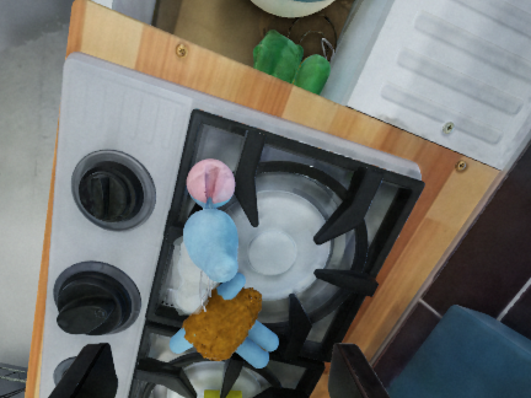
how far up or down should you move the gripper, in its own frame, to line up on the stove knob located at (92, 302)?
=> 2.6 centimeters down
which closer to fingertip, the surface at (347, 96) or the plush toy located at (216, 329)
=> The plush toy located at (216, 329)
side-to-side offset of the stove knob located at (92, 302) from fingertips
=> 8.3 centimeters left
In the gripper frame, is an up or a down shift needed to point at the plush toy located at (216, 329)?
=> Down
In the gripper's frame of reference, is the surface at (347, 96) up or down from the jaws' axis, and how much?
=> 9.5 centimeters up
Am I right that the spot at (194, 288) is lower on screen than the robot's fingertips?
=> No
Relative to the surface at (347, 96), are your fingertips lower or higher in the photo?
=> Lower
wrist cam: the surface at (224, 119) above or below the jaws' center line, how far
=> 8.0 centimeters up
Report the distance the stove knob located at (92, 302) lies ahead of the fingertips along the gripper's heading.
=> About 6.0 centimeters
